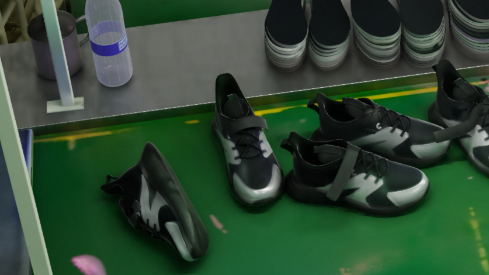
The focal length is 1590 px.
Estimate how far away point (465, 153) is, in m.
2.727
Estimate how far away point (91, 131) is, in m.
2.863
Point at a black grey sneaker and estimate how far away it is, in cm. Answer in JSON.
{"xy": [485, 142], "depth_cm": 268.8}
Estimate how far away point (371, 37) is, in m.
2.856
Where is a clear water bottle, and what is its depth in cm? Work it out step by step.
Location: (102, 10)
Endpoints: (90, 40), (126, 33)
Size in the image = sqrt((126 - 90)^2 + (40 - 33)^2) = 37 px
Actual size: about 6.6 cm
Distance = focal length * actual size / size in the image = 1590 * 6.6 / 37 = 283.6 cm
